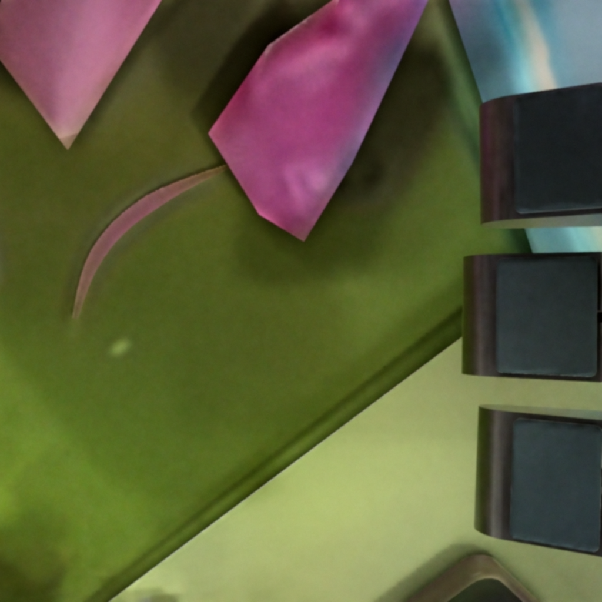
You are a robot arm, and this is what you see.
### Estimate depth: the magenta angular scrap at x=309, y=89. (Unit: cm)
15.4

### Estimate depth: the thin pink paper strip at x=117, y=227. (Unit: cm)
17.8

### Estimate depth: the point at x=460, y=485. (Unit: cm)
21.6

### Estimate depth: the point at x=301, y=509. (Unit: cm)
21.2

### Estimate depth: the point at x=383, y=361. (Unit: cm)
20.3

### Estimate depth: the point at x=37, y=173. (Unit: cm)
17.2

